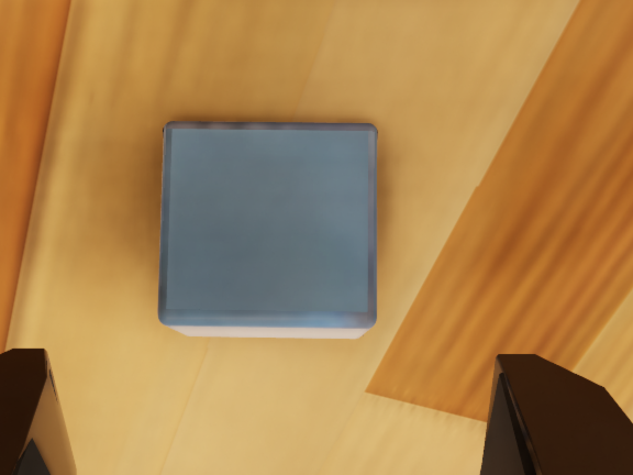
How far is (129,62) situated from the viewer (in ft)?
0.385

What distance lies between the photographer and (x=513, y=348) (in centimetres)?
14.9

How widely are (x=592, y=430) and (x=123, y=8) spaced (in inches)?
2.97

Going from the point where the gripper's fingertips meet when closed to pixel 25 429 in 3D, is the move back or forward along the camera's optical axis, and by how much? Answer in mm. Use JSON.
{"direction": "back", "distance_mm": 21}

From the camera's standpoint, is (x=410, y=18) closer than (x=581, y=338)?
Yes

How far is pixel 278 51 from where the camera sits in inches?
4.59

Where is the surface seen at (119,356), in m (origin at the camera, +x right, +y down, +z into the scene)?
(-0.033, 0.020, 0.149)

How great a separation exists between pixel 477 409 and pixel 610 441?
0.212 feet

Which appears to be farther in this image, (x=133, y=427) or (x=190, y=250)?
(x=133, y=427)

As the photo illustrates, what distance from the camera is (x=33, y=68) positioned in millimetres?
118

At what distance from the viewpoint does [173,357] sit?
5.89 inches

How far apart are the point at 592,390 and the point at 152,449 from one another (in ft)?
0.297

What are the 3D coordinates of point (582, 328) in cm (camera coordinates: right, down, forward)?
(4.3, 1.5, 14.6)

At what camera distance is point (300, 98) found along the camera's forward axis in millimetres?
121

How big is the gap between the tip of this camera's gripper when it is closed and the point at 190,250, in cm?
2.6

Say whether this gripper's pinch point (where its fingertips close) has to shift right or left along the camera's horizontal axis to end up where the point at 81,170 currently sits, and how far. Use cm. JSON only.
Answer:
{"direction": "left", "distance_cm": 2.9}

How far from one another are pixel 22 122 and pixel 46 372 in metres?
0.041

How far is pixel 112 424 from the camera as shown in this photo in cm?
15.9

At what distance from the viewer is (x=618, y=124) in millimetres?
124

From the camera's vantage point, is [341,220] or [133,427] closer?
[341,220]

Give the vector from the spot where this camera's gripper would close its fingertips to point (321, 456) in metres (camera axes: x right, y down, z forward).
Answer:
(0.006, 0.018, 0.054)

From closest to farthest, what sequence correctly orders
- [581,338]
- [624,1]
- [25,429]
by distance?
[25,429] → [624,1] → [581,338]

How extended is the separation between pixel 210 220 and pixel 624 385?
0.262 ft

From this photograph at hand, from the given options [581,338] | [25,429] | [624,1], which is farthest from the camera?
[581,338]

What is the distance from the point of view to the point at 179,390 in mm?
154

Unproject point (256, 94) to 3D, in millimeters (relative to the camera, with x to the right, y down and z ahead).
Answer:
(-8, -19, 120)

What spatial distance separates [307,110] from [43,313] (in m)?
0.057
